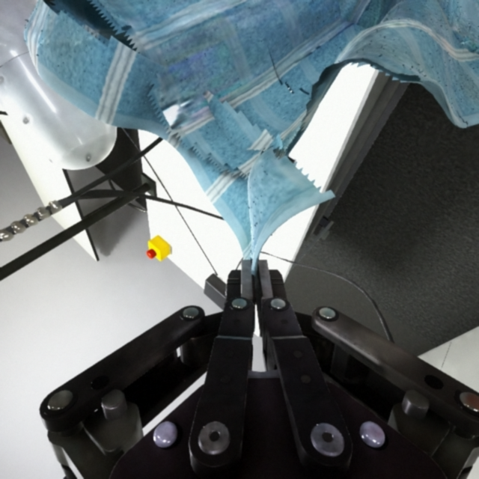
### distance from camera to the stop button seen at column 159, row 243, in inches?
53.1

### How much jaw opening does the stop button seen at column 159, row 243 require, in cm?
10.8

